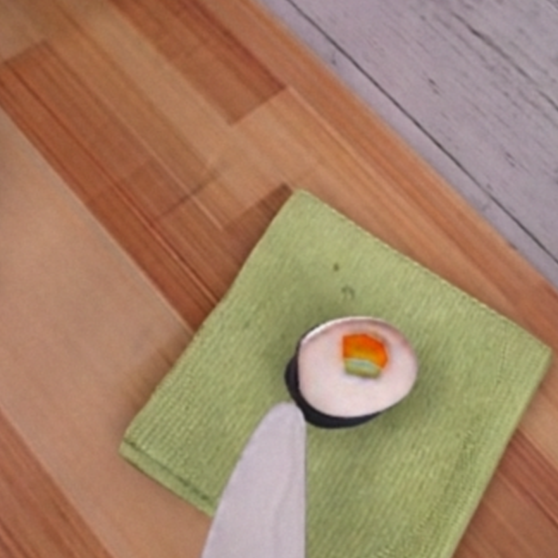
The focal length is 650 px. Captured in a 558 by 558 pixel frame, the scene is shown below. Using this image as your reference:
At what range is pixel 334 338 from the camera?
0.18 metres

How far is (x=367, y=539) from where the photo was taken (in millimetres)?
196

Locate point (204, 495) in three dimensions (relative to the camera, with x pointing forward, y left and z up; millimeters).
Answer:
(198, 22, -64)

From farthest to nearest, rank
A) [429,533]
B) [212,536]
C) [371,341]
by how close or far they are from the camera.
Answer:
[429,533] → [371,341] → [212,536]

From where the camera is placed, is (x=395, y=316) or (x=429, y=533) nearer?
(x=429, y=533)

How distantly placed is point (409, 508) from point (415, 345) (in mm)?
51

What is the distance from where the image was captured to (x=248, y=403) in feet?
0.67

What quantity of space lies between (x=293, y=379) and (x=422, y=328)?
0.06 meters

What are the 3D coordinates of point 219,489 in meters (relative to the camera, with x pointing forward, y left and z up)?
(0.197, 0.017, -0.063)

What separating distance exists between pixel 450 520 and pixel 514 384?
49 millimetres

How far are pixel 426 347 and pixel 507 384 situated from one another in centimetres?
2.9

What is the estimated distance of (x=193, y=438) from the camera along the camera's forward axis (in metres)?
0.20

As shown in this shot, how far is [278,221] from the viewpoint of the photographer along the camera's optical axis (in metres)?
0.23

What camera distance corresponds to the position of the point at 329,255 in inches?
8.79

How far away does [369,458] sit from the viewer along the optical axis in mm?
203

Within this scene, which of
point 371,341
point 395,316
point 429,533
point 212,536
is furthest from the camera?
point 395,316

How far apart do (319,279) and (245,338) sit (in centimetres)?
3.2

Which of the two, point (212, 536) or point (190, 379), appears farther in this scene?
point (190, 379)

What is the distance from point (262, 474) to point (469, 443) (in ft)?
0.28

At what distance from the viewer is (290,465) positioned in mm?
153

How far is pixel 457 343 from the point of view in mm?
217

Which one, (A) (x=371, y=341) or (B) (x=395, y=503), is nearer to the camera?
(A) (x=371, y=341)

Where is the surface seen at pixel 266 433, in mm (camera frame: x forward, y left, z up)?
(155, 3, -36)
